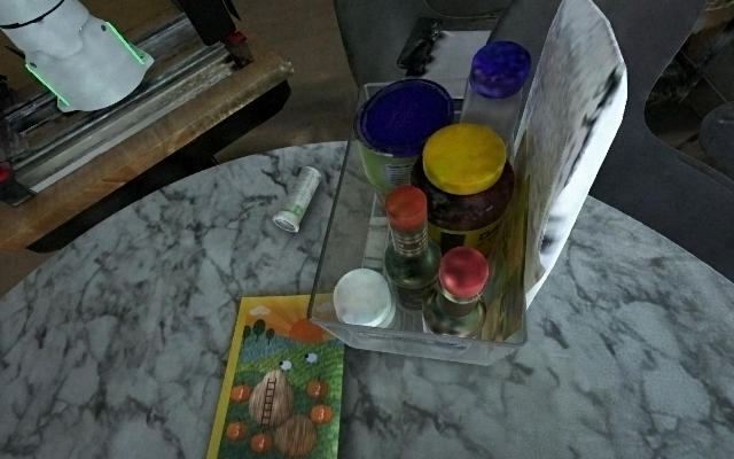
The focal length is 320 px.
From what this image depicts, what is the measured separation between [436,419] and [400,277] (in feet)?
0.485

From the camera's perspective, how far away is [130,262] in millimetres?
436

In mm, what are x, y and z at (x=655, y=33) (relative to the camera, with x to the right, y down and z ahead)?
(541, -367, 603)

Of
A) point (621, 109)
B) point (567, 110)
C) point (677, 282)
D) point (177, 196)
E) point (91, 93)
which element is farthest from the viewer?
point (91, 93)

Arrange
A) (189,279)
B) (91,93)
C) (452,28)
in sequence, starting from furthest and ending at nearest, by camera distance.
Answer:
(452,28)
(91,93)
(189,279)

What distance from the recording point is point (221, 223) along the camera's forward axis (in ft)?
1.449

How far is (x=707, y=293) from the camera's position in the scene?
0.304 m

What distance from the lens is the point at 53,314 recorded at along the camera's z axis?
0.416 metres

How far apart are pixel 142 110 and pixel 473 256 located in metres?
0.682

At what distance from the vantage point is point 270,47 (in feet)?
2.239

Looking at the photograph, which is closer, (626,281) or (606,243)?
(626,281)

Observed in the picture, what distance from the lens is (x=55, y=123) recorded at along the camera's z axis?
67.6 cm

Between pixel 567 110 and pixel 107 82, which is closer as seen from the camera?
pixel 567 110

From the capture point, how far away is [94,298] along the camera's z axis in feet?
1.369

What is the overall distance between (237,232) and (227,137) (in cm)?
33.7

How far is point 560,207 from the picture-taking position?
15.0 cm

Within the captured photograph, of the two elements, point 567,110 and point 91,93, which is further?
point 91,93

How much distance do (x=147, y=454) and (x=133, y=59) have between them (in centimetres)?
63.6

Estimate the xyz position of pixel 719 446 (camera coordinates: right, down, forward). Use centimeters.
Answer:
(27.7, 17.1, 25.2)

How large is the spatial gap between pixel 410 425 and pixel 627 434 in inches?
7.03

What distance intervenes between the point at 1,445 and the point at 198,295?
9.72 inches

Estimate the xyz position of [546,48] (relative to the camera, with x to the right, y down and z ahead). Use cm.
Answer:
(12.0, -12.1, 21.5)

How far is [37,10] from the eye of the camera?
0.461 meters
